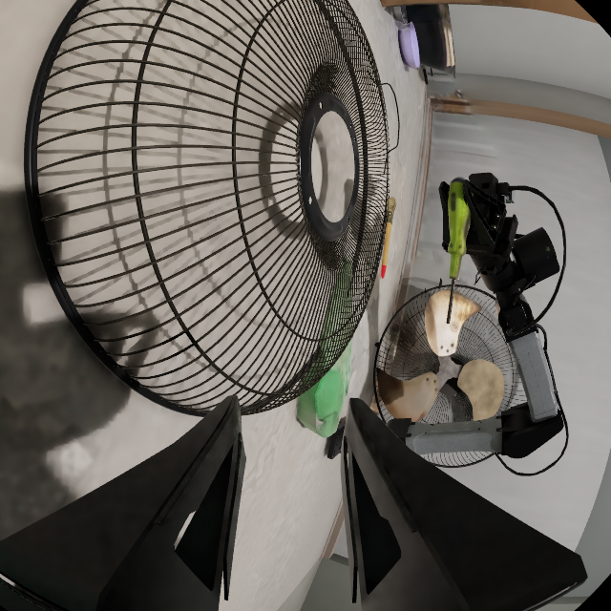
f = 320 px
farther from viewpoint the black fan cage at column 325, row 82 vs the beige fan blade at column 474, row 379: the beige fan blade
more distant of the purple bowl at column 409, row 55 / the green screwdriver at column 459, row 235: the purple bowl
shallower of the surface at column 541, row 518 and the surface at column 431, row 55: the surface at column 541, row 518
the surface at column 577, row 515 depth (from camera): 608 millimeters
depth at the surface at column 575, row 387: 754 millimeters
camera-to-surface at column 590, row 255 distance: 828 millimeters
